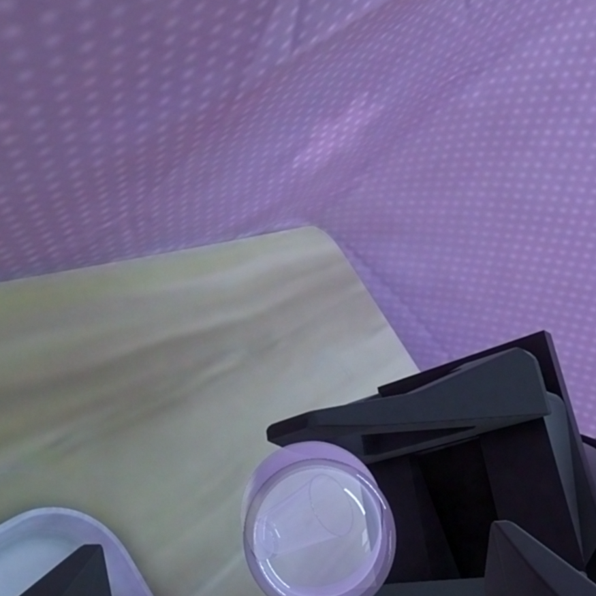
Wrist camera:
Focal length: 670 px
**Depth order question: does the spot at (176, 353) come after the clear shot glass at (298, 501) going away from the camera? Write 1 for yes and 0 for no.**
1

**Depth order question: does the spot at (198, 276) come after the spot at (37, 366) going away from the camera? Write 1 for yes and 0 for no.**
1

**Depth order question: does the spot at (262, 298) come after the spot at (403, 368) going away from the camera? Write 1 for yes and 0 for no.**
0

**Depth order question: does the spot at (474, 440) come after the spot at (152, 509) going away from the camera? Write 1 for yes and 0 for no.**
0

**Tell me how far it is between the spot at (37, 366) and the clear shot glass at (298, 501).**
25.2 cm.

